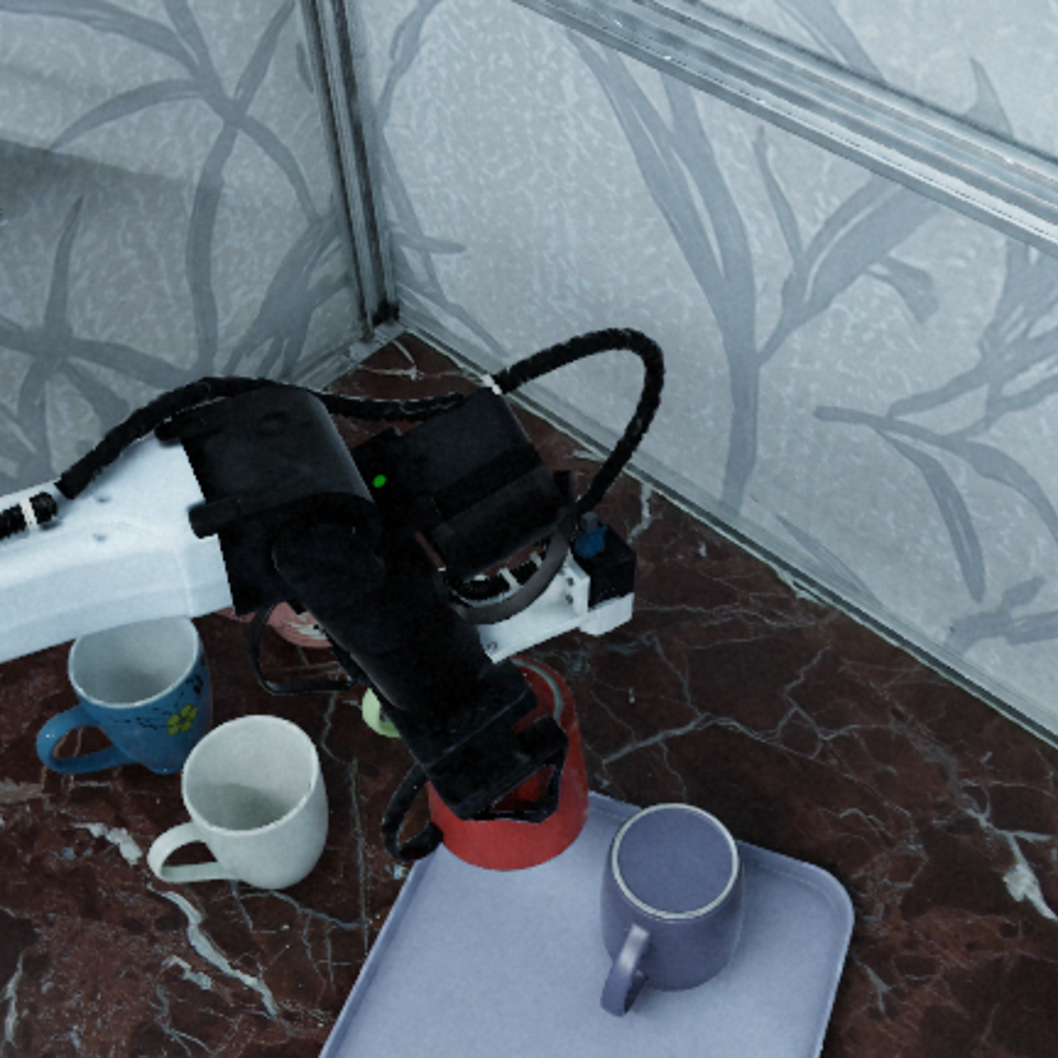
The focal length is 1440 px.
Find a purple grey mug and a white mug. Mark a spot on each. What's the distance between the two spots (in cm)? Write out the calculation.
Purple grey mug: at (682, 873), depth ≈ 82.6 cm
White mug: at (265, 772), depth ≈ 92.7 cm
Gap in the image plane ≈ 26.0 cm
Depth gap = 92.7 - 82.6 = 10.1 cm
Straight-line distance = sqrt(gap in the image plane^2 + depth gap^2) = sqrt(26.0^2 + 10.1^2) = 27.9 cm
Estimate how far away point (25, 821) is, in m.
0.962
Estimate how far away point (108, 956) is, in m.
0.899
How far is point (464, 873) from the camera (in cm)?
92.3
